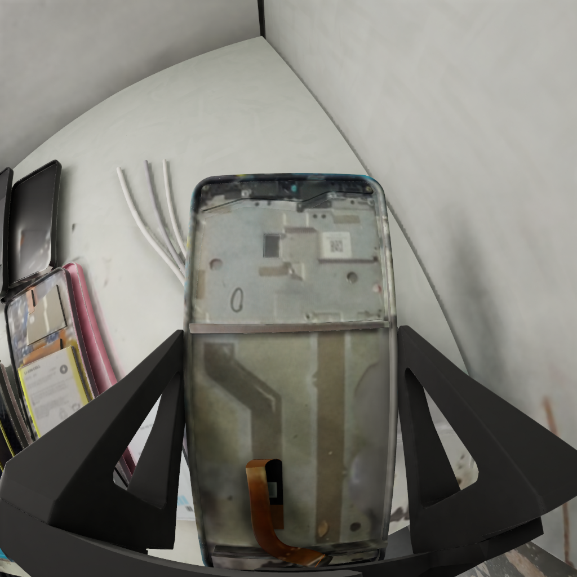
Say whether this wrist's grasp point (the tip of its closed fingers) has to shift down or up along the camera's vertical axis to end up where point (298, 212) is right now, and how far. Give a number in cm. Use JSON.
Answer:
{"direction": "up", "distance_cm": 4.7}

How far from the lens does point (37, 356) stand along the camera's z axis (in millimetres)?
162

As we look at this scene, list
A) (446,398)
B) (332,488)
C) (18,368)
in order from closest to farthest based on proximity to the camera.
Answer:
(446,398)
(332,488)
(18,368)

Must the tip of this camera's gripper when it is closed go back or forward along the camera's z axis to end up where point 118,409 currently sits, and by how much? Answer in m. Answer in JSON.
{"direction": "back", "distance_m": 0.047}

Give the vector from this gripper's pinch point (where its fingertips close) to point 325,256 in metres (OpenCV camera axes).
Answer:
(0.013, -0.030, 0.003)

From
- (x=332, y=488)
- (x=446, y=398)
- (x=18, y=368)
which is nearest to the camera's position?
(x=446, y=398)

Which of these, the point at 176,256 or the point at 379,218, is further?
the point at 176,256

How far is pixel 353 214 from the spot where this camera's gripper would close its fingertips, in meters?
0.053

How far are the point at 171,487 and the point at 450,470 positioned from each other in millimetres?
92

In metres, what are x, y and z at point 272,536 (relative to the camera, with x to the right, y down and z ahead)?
(-0.006, 0.088, 0.081)

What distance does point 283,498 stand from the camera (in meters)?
0.093

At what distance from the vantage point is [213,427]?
97mm

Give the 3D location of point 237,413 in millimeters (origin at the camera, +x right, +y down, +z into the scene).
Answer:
(-18, 44, 98)

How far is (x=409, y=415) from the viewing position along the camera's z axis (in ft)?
0.285

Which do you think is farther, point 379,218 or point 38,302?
point 38,302

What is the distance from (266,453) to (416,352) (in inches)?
2.45

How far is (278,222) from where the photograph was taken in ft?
0.360

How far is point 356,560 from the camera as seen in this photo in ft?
0.286

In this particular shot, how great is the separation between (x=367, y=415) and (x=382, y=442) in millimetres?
13

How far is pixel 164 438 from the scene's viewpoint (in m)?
0.085

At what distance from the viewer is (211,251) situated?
0.108m

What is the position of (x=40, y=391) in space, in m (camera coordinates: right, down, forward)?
(-0.179, 0.075, 0.156)

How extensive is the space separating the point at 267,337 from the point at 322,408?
0.032 metres

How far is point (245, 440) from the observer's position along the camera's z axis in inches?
3.81

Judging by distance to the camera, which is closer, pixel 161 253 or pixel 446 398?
pixel 446 398

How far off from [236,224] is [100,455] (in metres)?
0.088

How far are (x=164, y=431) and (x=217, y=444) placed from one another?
21 millimetres
